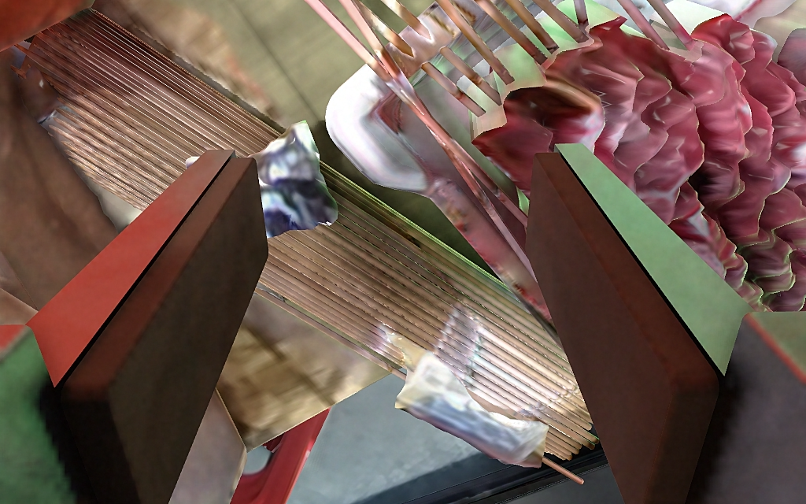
I'm aiming for the spot at pixel (x=72, y=36): left or right from here?
left

I'm aiming for the spot at pixel (x=333, y=255): left or right from here?
left

sideways and vertical correction to aim the gripper at the spot at pixel (x=395, y=240)? Use cm.
left: 0.1 centimetres / down: 8.4 centimetres

